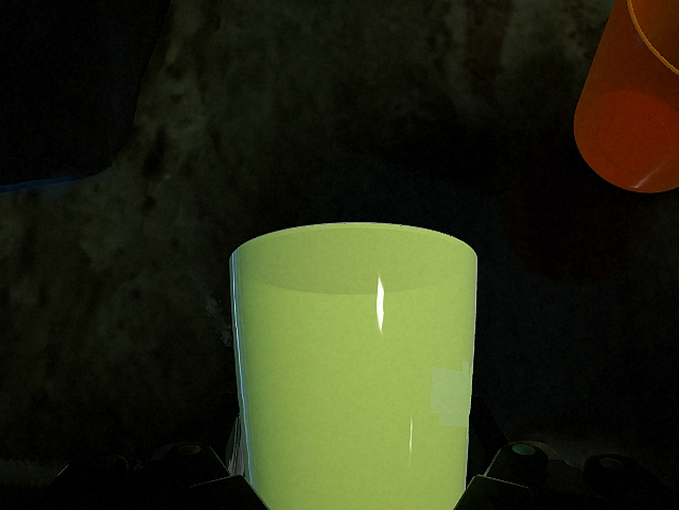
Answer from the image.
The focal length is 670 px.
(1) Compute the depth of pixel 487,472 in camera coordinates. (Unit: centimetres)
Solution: around 14.8cm
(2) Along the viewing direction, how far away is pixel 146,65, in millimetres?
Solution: around 306mm
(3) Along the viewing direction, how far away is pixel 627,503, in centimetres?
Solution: around 13.8cm
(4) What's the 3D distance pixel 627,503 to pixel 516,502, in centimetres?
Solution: around 2.7cm
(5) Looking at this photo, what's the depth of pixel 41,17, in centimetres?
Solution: around 29.0cm
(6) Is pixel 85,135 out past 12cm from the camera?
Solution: yes
